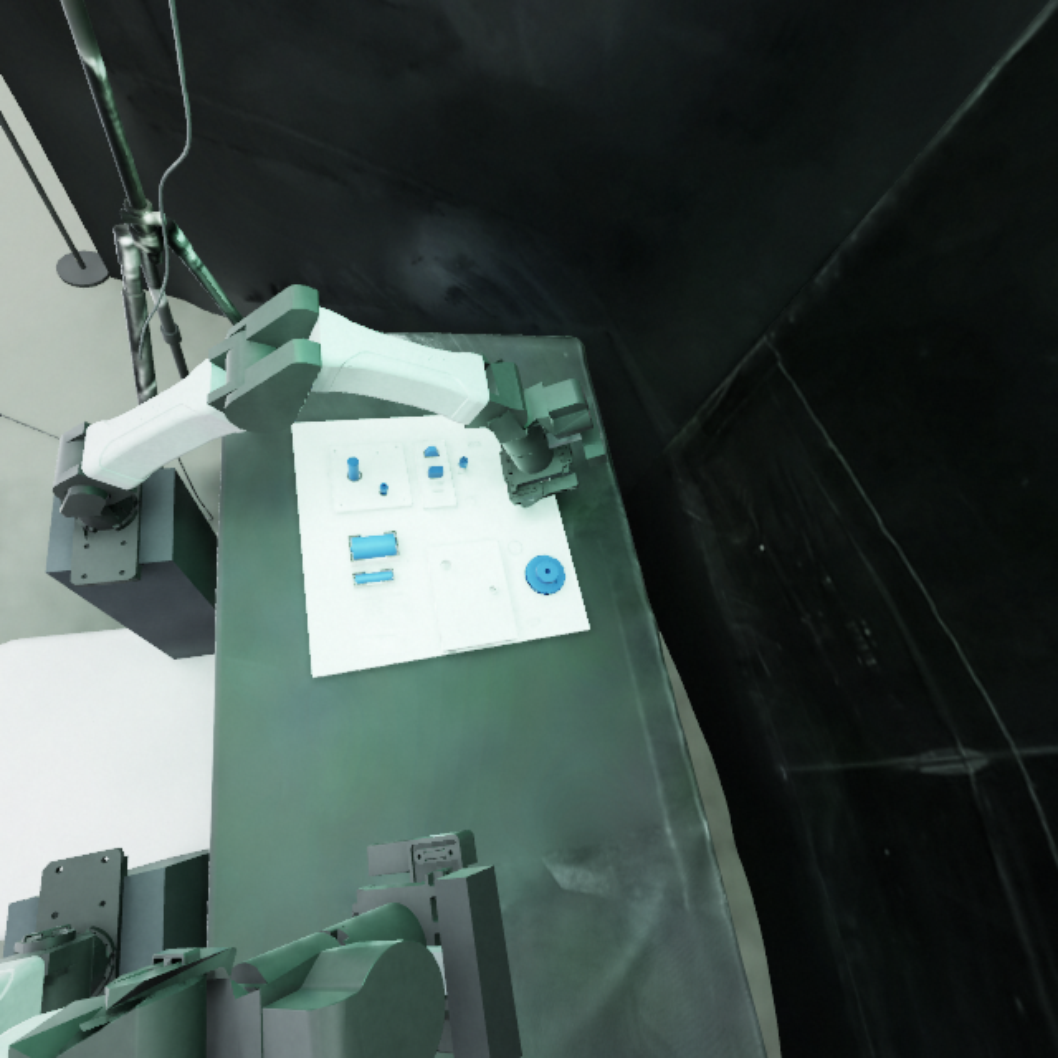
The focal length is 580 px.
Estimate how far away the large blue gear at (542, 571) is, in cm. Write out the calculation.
Actual size ≈ 6.2 cm
Opposite edges: (530, 559), (560, 589)
Size in the image = √((560 - 530)² + (589 - 559)²) = 42 px
Distance = focal length × actual size / size in the image = 580 × 6.2 / 42 = 85.6 cm
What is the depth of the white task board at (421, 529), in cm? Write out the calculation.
Actual size ≈ 38.2 cm
Opposite edges: (302, 551), (557, 506)
Size in the image = √((557 - 302)² + (551 - 506)²) = 259 px
Distance = focal length × actual size / size in the image = 580 × 38.2 / 259 = 85.5 cm
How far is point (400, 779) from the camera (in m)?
0.719
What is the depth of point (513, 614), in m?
0.820
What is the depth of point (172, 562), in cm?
77.2
